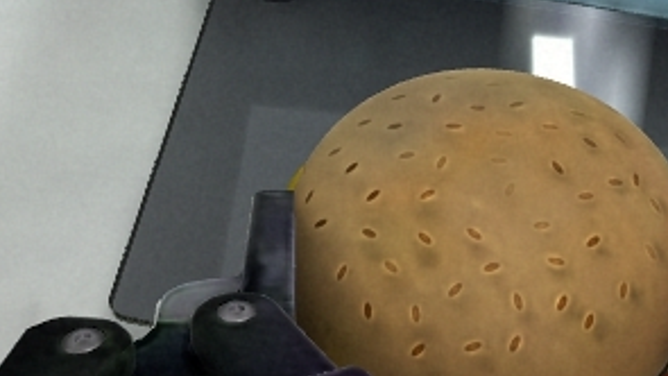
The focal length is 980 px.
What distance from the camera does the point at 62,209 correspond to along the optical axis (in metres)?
0.315

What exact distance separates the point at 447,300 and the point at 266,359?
3.7 cm

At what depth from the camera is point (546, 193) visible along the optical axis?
0.146m

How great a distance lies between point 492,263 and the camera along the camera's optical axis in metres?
0.140

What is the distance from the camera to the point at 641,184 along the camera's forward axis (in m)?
0.150

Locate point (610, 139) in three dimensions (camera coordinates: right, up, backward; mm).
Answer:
(43, 7, -154)

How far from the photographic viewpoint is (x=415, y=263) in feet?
0.464

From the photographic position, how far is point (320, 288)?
0.146m

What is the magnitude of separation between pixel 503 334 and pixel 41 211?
0.214 metres

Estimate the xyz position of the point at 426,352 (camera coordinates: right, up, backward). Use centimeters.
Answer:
(1.3, -2.3, -13.8)

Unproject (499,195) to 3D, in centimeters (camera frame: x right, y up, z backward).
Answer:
(2.4, -0.1, -14.5)

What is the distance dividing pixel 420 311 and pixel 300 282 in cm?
2.1

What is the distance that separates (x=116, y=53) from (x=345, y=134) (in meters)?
0.207

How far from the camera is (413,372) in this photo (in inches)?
5.46

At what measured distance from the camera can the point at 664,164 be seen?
0.157 meters

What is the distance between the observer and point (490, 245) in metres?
0.141
